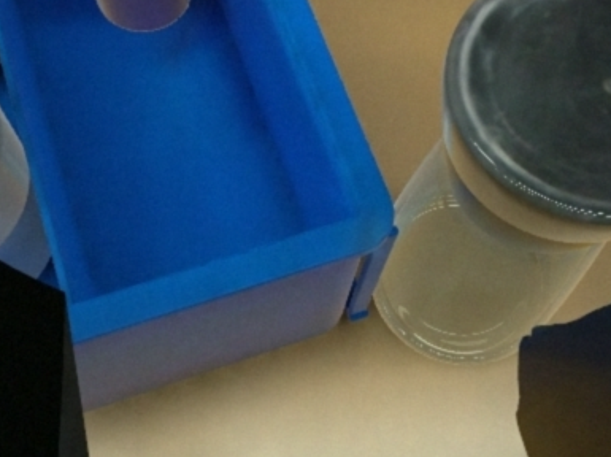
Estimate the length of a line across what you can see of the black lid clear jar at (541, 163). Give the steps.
True size ≈ 5.2 cm
Edges: (447, 47), (606, 242)
Size in pixels = sqrt((606 - 447)^2 + (242 - 47)^2) = 252 px
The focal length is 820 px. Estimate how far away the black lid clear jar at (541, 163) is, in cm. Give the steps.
Depth = focal length * true size / size in pixels = 820 * 5.2 / 252 = 16.9 cm
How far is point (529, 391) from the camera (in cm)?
11.0
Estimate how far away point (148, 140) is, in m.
0.30
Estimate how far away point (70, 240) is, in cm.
25.6
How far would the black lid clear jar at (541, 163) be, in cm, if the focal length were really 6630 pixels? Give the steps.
Depth = focal length * true size / size in pixels = 6630 * 5.2 / 252 = 136.8 cm
